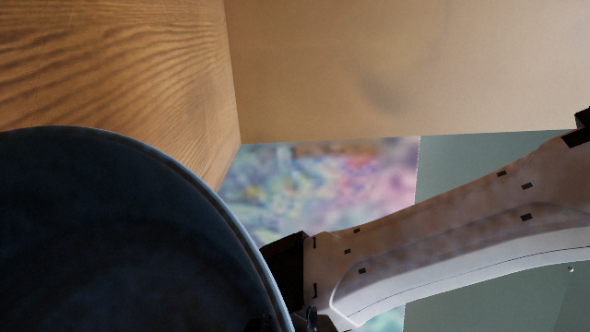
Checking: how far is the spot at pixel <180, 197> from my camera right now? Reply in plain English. The estimated depth of the spot at pixel <180, 197> from the camera is 112 mm.
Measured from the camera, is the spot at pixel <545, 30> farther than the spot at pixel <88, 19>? Yep.
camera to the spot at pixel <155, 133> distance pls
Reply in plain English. The range from the camera to the spot at pixel <155, 133> is 380 mm.
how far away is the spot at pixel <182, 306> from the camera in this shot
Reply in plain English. In camera coordinates, the spot at pixel <182, 306> has a depth of 140 mm.
